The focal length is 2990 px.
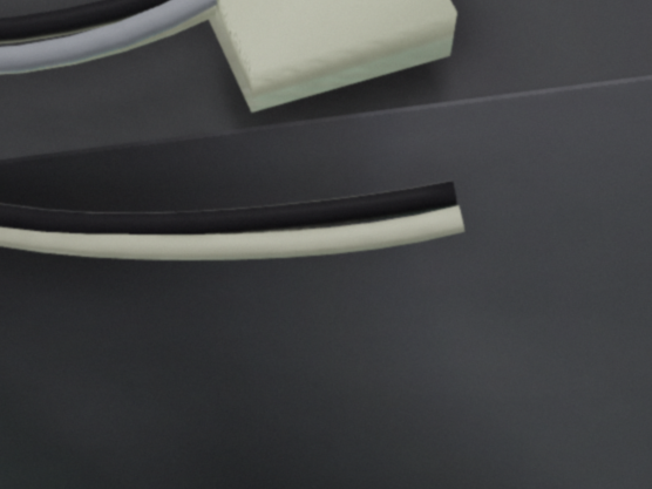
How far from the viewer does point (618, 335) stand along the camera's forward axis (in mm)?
251

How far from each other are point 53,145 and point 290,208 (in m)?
0.020

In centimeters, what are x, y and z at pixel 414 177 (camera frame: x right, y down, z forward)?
(0.7, -0.5, 22.4)

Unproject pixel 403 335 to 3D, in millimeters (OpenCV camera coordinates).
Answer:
(6, 8, 247)

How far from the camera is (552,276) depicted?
0.240 metres

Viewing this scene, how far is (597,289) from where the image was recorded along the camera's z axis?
24.3cm

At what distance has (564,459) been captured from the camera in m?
0.272

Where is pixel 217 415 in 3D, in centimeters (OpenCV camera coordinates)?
(-0.9, 1.5, 25.7)

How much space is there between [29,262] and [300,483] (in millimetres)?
51

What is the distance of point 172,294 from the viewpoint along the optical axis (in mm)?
236

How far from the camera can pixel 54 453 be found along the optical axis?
260 millimetres

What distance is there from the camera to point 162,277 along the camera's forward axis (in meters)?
0.234

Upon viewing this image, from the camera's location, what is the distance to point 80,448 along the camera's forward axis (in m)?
0.260

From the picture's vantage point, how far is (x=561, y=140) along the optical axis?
8.70 inches

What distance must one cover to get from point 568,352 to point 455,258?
0.021 metres
